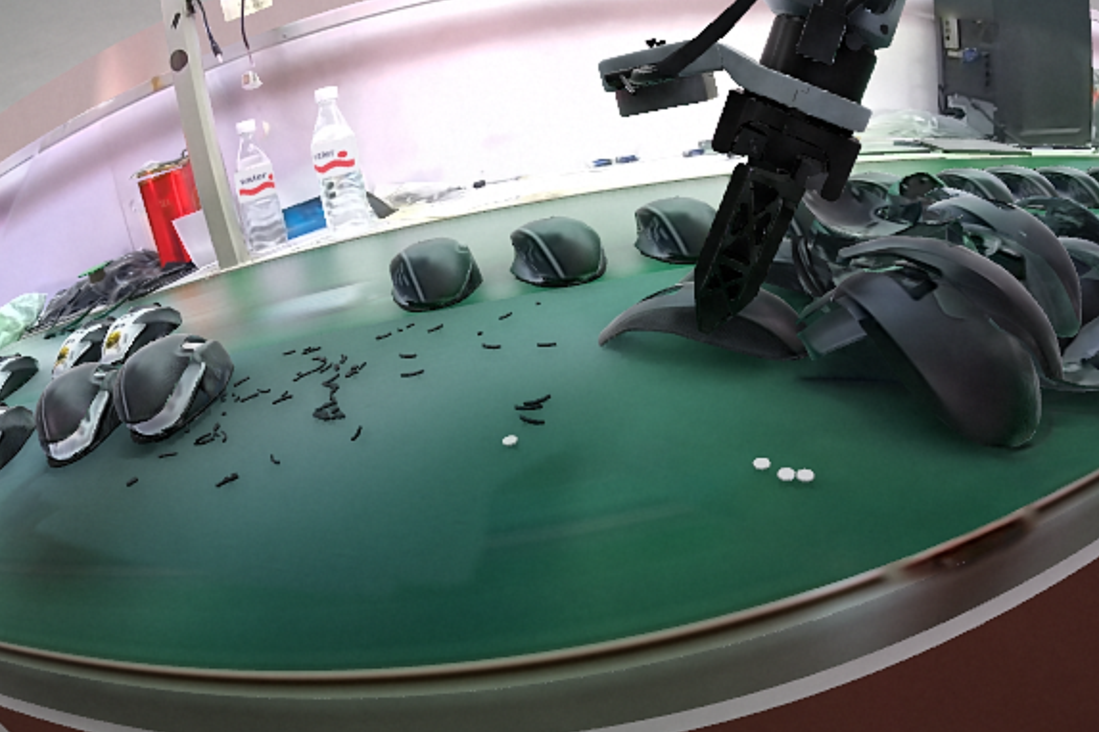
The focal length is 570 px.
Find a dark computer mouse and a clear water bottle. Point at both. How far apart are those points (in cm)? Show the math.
Dark computer mouse: at (428, 274), depth ~ 40.6 cm
Clear water bottle: at (350, 200), depth ~ 74.2 cm
Gap in the image plane ~ 26.8 cm
Depth gap = 74.2 - 40.6 = 33.6 cm
Total distance = sqrt(gap in the image plane**2 + depth gap**2) = sqrt(26.8**2 + 33.6**2) = 43.0 cm
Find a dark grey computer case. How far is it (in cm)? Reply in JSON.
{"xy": [1048, 43], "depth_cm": 83.9}
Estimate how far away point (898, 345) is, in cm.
19.7
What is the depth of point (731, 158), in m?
0.905
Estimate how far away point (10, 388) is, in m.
0.414
